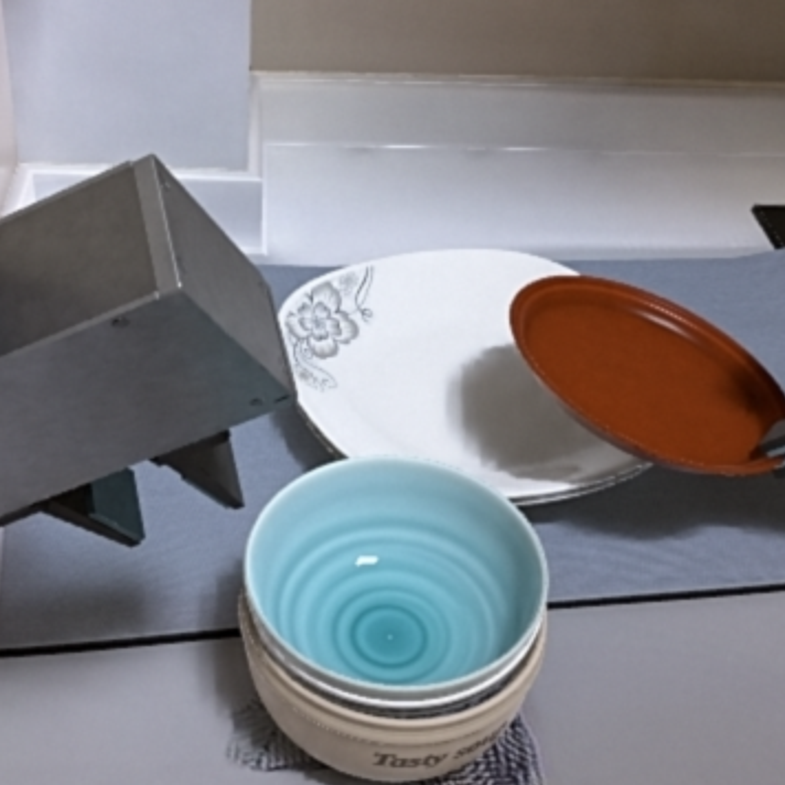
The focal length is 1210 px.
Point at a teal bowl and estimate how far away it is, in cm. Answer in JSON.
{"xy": [351, 547], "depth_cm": 53.6}
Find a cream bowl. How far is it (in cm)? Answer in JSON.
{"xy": [373, 753], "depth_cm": 45.5}
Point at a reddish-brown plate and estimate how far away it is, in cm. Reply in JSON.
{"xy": [631, 358], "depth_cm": 61.3}
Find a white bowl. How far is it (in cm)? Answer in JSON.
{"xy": [406, 706], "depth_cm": 43.9}
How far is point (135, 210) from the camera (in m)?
0.31
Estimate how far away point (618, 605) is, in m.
0.57
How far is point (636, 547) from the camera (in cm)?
59.4
